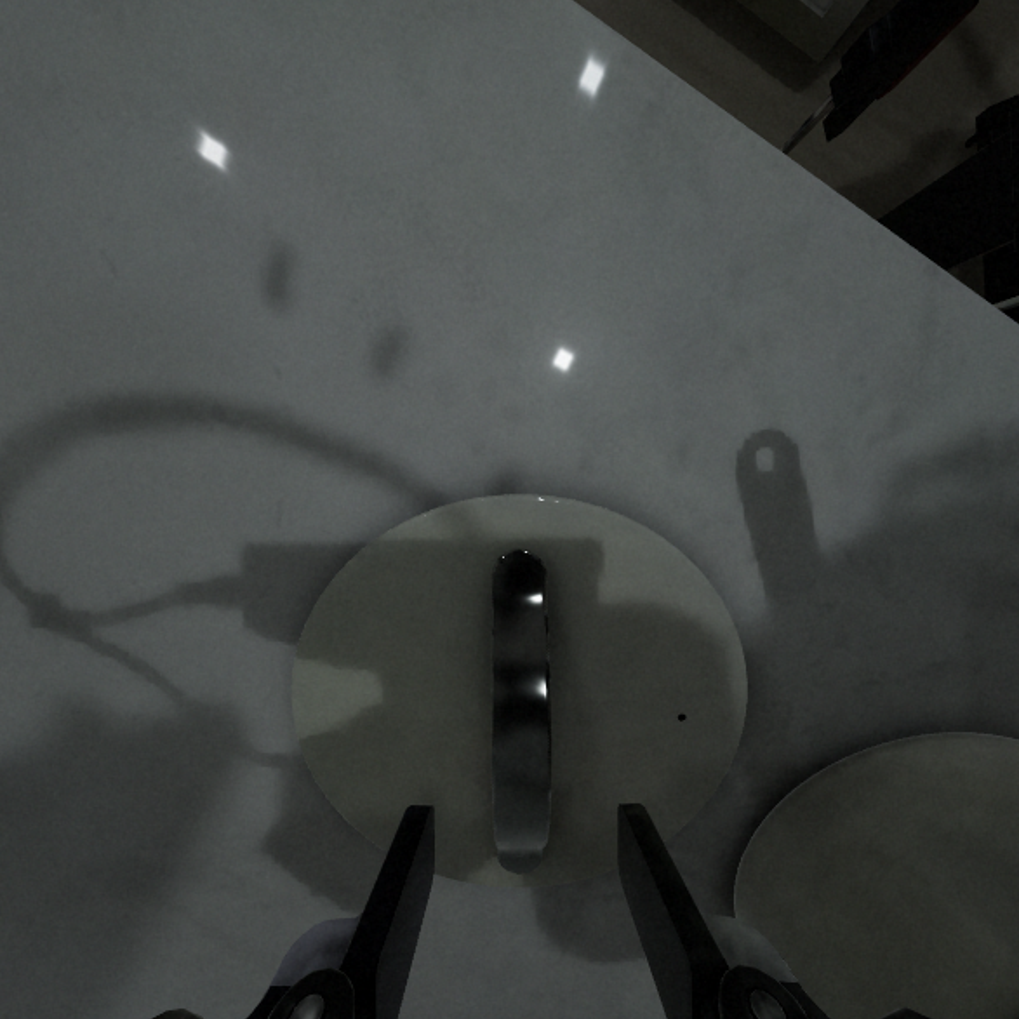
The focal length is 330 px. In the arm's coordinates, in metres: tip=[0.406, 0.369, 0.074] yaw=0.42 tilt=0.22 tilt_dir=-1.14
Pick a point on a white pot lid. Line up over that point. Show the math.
White pot lid: pixel (597, 673)
Where the gripper would land: (524, 767)
Gap right in the picture ≈ 0.032 m
Gap up in the picture ≈ 0.015 m
Picture right, in the arm's axes = (cos(yaw), sin(yaw)) = (cos(0.42), sin(0.42)) = (0.913, 0.408)
Picture up, in the arm's axes = (-sin(yaw), cos(yaw)) = (-0.408, 0.913)
Move = gap right × picture right + gap up × picture up = 0.032 × (0.913, 0.408) + 0.015 × (-0.408, 0.913) = (0.023, 0.027) m
New position = tip + move = (0.406, 0.369) + (0.023, 0.027) = (0.429, 0.396) m
Length of the move = √(0.023² + 0.027²) = 0.035 m
Already lined up (within 0.02 m)? 0.035 ≥ 0.02, so no
